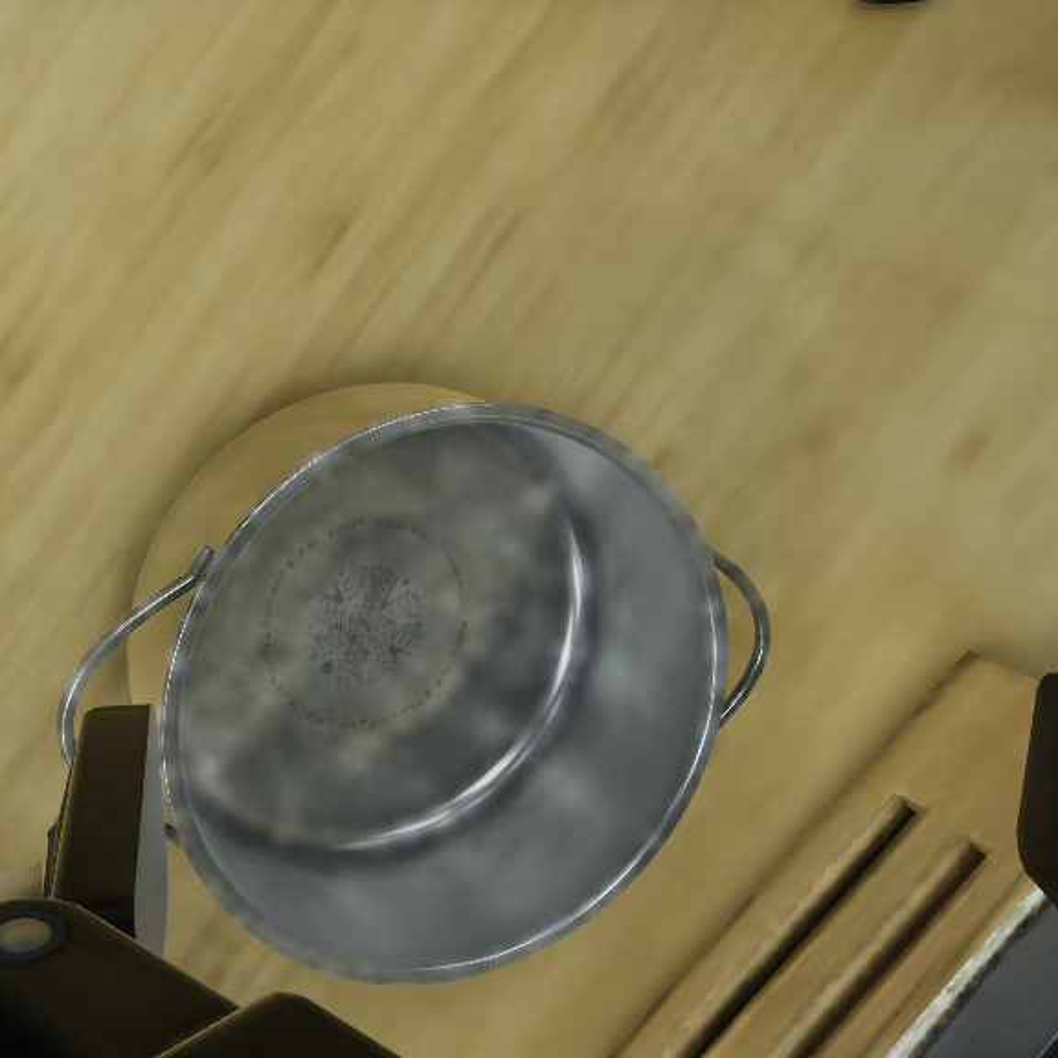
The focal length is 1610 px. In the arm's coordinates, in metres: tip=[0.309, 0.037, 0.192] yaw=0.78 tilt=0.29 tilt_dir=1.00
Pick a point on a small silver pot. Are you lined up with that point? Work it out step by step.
Small silver pot: at (371, 577)
Where the gripper would land: (164, 403)
Offset right in the picture ≈ 0.045 m
Offset up in the picture ≈ -0.044 m
Picture right, in the arm's axes = (cos(yaw), sin(yaw)) = (cos(0.78), sin(0.78)) = (0.711, 0.703)
Picture up, in the arm's axes = (-sin(yaw), cos(yaw)) = (-0.703, 0.711)
Move = offset right × picture right + offset up × picture up = 0.045 × (0.711, 0.703) + (-0.044) × (-0.703, 0.711) = (0.063, 0.000) m
New position = tip + move = (0.309, 0.037) + (0.063, 0.000) = (0.372, 0.037) m
Length of the move = √(0.063² + 0.000²) = 0.063 m
Lined up (within 0.02 m)? 0.063 ≥ 0.02, so no
